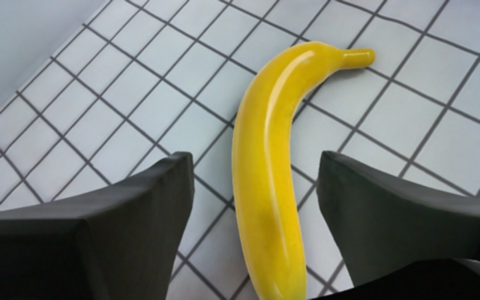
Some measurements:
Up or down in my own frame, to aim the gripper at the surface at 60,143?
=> Down.
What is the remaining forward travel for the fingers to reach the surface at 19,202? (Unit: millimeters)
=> 76 millimeters.
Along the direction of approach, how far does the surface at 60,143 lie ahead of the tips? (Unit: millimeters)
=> 105 millimeters.
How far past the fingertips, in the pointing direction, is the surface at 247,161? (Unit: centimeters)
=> 3.0 centimeters.
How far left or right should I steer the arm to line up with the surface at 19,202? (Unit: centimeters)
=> Left: 19.1 centimeters.
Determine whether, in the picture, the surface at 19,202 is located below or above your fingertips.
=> Below.
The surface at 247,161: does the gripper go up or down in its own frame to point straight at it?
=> Down.
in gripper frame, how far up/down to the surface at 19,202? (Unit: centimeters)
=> Down: 7.0 centimeters.
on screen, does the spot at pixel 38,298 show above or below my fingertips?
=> Below.
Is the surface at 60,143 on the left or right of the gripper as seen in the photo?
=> Left.
